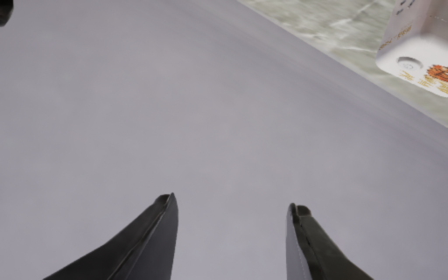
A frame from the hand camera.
whats the distance to the point at [115, 126] from the gripper fingers -> ~367 mm
whats the distance to the point at [257, 155] from the gripper fingers -> ~415 mm
whats the distance to the point at [166, 11] from the gripper fingers -> ~408 mm
